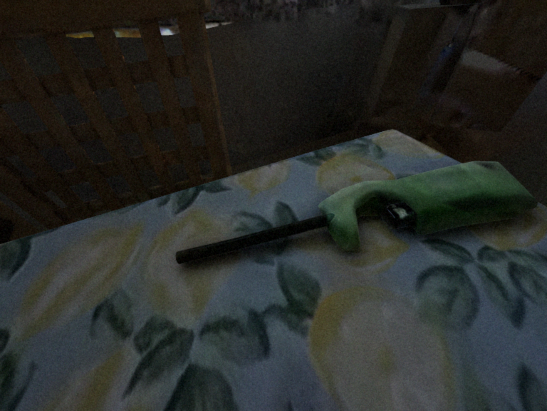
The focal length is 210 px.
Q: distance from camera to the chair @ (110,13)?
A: The camera is 10.5 inches from the chair @ (110,13).
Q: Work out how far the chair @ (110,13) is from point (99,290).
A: It comes to 13.3 inches.
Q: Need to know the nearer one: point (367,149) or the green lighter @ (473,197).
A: The green lighter @ (473,197) is the nearer one.
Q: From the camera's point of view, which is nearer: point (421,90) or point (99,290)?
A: That would be point (99,290).
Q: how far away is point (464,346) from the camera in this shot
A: Around 4.5 inches.
